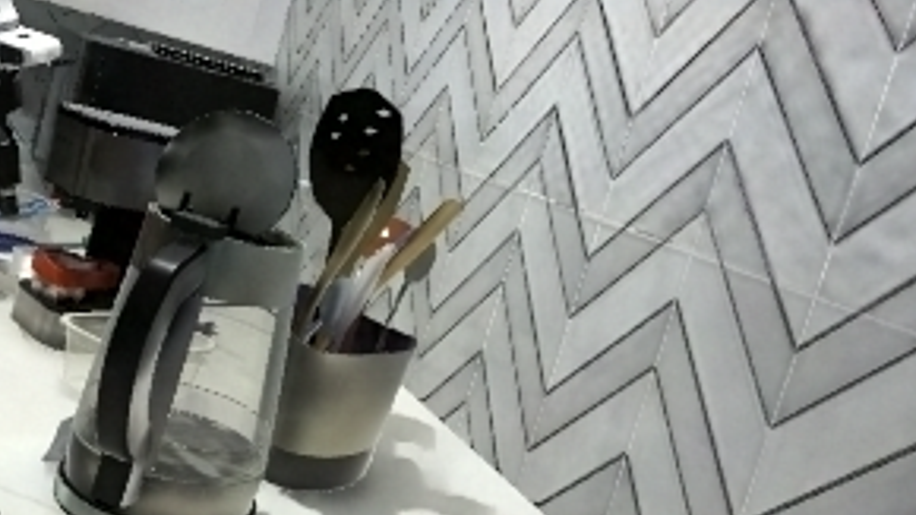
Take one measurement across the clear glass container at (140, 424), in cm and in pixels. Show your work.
Actual size: about 12.9 cm
Edge pixels: (120, 291), (286, 346)
Size in the image = sqrt((286 - 120)^2 + (346 - 291)^2) = 175 px
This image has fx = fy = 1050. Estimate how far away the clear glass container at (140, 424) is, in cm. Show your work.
Depth = focal length * actual size / size in the image = 1050 * 12.9 / 175 = 77.4 cm
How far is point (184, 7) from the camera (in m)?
2.200
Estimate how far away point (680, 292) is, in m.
0.944
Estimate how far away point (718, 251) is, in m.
0.910
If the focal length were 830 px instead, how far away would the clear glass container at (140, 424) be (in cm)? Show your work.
Depth = focal length * actual size / size in the image = 830 * 12.9 / 175 = 61.2 cm
